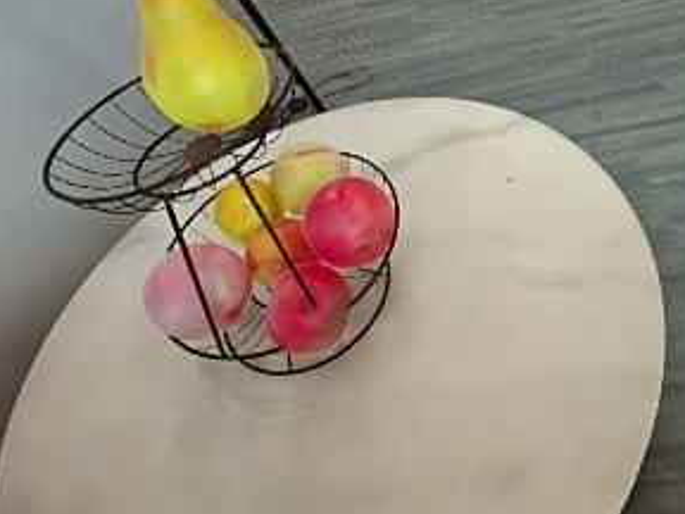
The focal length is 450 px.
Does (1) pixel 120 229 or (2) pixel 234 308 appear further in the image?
(1) pixel 120 229

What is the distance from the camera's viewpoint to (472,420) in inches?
14.40

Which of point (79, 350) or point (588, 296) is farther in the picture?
point (79, 350)

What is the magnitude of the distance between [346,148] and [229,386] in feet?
1.119

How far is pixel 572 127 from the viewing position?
88.6 centimetres

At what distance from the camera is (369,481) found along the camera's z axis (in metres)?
0.376

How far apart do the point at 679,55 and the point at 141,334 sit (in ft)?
3.907

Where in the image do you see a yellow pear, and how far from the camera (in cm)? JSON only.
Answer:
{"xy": [200, 51], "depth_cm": 26.7}

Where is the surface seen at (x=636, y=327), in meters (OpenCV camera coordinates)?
(0.250, 0.060, 0.346)

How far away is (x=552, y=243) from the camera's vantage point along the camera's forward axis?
42.5 centimetres

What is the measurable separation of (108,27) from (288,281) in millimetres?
765

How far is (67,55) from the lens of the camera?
0.811m

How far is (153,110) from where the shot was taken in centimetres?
96.5

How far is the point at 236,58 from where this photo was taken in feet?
0.903

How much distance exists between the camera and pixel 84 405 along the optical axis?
0.546 m

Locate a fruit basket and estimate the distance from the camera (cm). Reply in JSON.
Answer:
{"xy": [203, 143], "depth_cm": 32.9}

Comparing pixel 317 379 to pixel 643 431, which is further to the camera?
pixel 317 379

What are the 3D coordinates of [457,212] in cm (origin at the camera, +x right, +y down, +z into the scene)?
(13.5, -5.2, 49.9)

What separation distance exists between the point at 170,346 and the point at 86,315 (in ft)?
0.480

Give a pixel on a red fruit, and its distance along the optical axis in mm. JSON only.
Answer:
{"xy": [288, 329], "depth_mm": 365}
